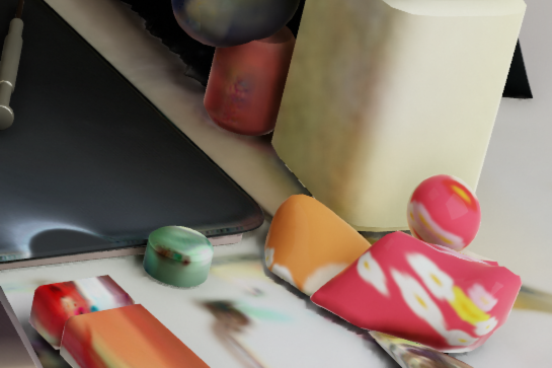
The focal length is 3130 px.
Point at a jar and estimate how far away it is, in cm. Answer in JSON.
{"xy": [418, 94], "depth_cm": 77.5}
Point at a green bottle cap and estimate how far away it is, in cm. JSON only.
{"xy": [186, 252], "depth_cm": 74.6}
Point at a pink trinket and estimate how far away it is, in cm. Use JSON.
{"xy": [478, 293], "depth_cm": 74.0}
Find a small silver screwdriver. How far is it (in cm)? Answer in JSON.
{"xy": [16, 26], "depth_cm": 83.1}
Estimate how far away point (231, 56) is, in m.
0.817
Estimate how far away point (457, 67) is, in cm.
77.7
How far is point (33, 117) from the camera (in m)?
0.798
